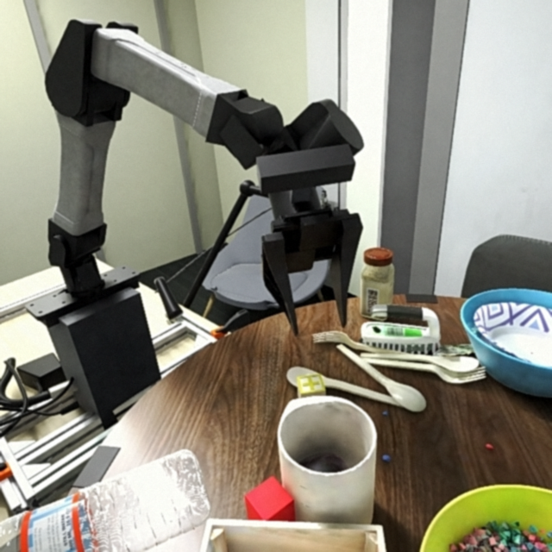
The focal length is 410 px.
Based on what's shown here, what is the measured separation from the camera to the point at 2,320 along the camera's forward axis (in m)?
1.21

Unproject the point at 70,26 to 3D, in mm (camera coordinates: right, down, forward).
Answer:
(-241, -293, 486)

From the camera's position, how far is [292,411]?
0.36 m

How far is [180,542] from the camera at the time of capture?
363 millimetres

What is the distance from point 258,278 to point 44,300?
1.63 meters

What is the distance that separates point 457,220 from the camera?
1.99 m

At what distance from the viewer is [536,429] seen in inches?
17.52

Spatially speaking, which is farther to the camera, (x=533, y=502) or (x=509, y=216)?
(x=509, y=216)

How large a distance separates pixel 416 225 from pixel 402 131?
0.48m

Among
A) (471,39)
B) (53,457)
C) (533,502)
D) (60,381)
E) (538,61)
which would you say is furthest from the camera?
(471,39)

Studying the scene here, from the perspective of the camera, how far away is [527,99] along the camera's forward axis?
5.265 ft

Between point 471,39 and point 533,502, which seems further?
point 471,39

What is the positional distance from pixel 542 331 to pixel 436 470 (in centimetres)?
26.4

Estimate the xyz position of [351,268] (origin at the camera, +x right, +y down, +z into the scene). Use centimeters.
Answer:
(8.1, -0.8, 44.2)

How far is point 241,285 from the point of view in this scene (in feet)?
7.61

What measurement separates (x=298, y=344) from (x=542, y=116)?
61.48 inches

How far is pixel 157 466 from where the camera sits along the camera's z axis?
0.36 metres
